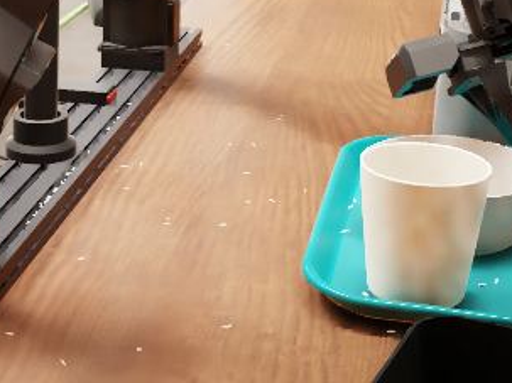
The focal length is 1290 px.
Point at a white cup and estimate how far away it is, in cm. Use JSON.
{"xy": [426, 247], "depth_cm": 73.3}
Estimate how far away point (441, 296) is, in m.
0.746
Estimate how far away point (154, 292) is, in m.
0.789
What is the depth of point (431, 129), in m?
1.095
